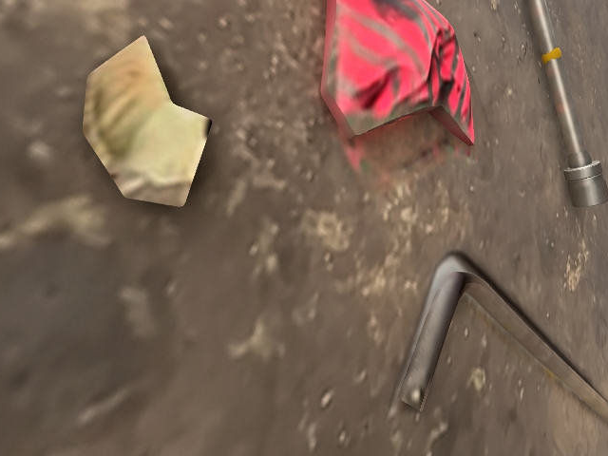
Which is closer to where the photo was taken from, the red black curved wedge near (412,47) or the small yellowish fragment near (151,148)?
The small yellowish fragment.

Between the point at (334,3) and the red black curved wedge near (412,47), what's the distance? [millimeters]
52 mm.

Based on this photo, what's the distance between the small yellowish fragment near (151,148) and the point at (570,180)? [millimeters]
413 mm.

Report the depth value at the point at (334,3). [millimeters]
158 mm.

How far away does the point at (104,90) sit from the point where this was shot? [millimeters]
109 mm.

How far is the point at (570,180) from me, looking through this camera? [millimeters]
310 mm.

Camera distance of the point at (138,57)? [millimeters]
114 mm.

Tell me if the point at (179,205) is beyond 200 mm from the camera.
No.

